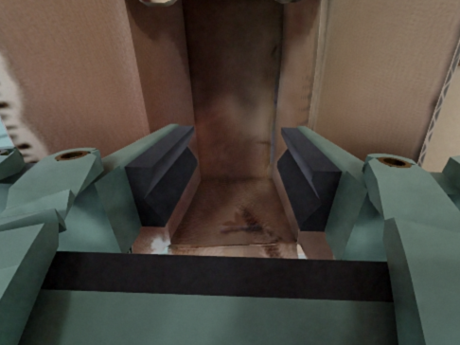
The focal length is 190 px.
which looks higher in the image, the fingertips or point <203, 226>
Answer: the fingertips
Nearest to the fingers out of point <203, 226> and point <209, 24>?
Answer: point <203, 226>
